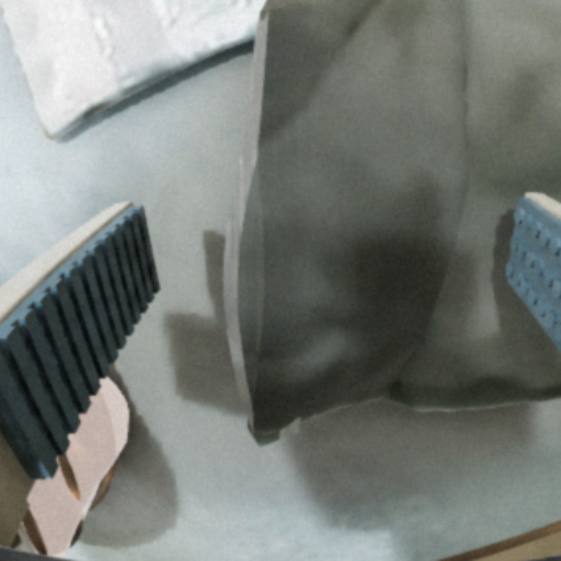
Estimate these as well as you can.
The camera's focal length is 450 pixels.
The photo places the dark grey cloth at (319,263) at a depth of 3.2 in.
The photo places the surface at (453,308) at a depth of 4.2 in.
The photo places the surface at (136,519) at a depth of 7.0 in.
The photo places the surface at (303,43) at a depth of 2.8 in.
